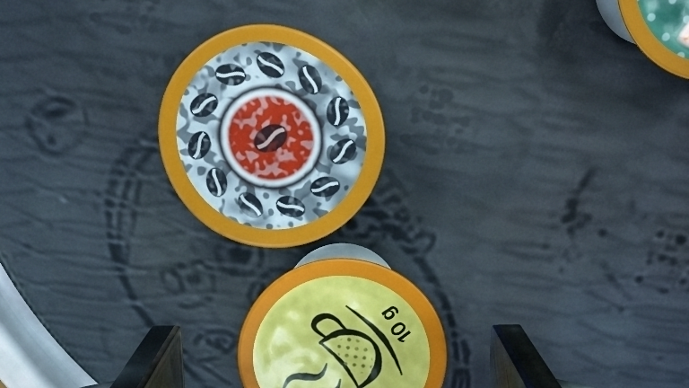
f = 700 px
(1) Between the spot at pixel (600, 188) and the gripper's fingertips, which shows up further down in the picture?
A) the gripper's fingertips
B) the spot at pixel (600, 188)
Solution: A
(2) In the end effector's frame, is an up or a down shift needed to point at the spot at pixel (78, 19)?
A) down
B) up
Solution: B
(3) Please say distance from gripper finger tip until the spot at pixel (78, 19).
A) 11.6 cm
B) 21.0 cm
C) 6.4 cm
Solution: A
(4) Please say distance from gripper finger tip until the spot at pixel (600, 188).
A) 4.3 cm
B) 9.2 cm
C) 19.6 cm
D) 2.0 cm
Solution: B
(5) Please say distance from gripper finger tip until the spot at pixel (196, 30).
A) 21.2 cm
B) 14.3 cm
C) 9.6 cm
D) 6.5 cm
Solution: C
